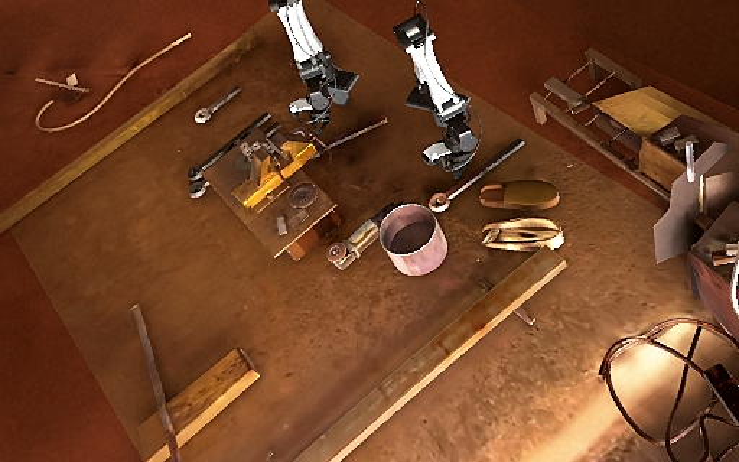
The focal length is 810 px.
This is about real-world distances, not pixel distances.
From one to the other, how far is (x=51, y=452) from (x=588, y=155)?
76.69 inches

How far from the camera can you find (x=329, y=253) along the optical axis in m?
2.56

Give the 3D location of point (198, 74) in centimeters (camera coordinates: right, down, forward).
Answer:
(-71.3, -65.3, 338.2)

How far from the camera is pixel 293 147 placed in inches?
106.00

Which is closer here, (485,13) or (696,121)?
(696,121)

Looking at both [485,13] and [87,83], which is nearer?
[485,13]

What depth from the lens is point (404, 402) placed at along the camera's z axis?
7.338 feet

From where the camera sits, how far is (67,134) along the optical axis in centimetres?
353.4

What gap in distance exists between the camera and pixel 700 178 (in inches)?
79.61

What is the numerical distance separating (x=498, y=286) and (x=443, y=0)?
4.458ft

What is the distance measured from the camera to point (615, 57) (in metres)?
2.69

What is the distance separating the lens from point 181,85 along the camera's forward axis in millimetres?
3381

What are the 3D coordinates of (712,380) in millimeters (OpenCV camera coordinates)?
(848, 370, 2007)

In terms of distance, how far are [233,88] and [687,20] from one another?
172.0cm

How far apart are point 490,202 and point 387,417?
2.400 feet

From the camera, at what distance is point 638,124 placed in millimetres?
2369

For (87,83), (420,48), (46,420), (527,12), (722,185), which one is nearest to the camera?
(722,185)
